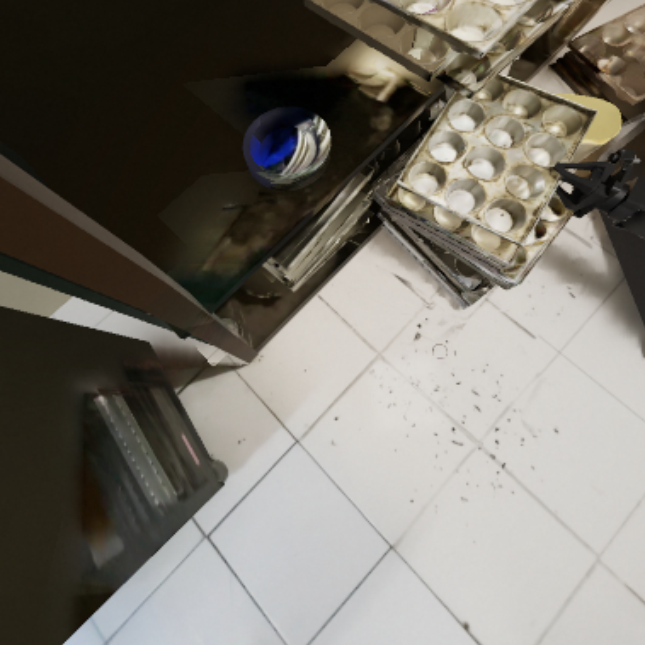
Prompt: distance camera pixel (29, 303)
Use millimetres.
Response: The depth is 838 mm.

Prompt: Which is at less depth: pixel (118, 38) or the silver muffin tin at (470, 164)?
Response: It's pixel (118, 38).

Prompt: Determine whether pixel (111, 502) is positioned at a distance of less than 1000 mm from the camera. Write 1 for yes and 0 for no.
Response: 1

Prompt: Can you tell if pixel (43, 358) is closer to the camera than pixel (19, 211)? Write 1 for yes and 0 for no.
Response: 0

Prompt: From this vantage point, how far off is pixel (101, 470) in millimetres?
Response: I'd estimate 475 mm.

